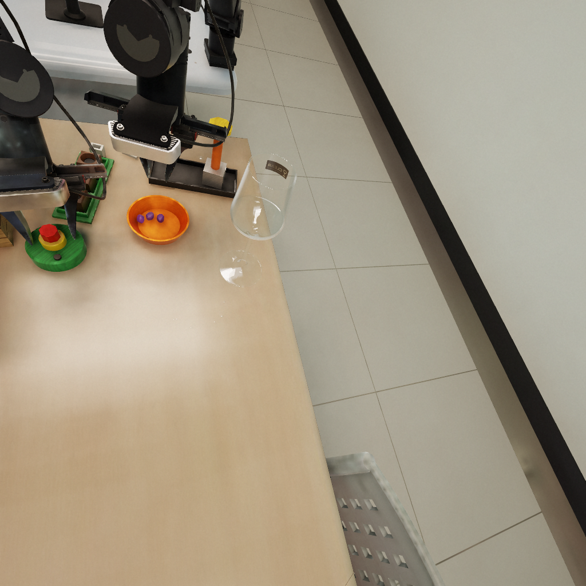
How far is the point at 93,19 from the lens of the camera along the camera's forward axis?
2.426 feet

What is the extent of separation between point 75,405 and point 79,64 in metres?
0.707

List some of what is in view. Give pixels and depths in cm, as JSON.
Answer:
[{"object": "orange bowl", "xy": [162, 237], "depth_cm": 54.2}, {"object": "stemmed glass", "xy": [262, 214], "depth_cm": 39.5}]

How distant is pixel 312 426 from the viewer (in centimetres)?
48.2

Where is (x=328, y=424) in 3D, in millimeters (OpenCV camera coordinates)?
(134, 502, 1242)

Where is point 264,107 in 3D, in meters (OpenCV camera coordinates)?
(-0.175, -1.145, 2.004)

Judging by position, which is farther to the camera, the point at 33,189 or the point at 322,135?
the point at 322,135

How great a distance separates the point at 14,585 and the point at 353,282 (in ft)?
4.709

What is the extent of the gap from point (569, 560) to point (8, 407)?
6.335ft

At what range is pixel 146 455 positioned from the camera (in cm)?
40.4

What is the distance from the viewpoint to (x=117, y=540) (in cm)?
36.1

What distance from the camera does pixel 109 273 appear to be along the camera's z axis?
493 mm

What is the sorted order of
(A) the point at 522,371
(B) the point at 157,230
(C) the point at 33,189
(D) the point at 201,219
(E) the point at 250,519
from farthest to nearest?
(A) the point at 522,371 → (D) the point at 201,219 → (B) the point at 157,230 → (E) the point at 250,519 → (C) the point at 33,189

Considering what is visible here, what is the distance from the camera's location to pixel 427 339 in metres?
1.576

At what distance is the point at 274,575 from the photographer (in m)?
0.389

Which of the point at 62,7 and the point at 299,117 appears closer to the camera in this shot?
the point at 62,7

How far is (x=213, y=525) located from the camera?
0.393 metres

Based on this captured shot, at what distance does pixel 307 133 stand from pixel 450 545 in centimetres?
214.0
